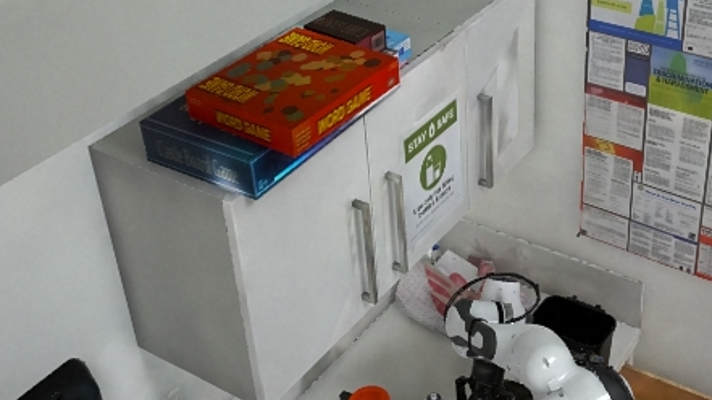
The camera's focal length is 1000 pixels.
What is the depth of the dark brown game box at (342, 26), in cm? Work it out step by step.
True span ≈ 13.5 cm
Edge pixels: (316, 18), (385, 39)
Span in pixels = √((385 - 316)² + (39 - 18)²) = 72 px
Distance from the camera = focal length × true span / span in pixels = 1000 × 13.5 / 72 = 187.5 cm
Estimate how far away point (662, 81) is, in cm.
224.6
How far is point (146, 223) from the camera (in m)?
1.714
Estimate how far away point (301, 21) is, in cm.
211.1
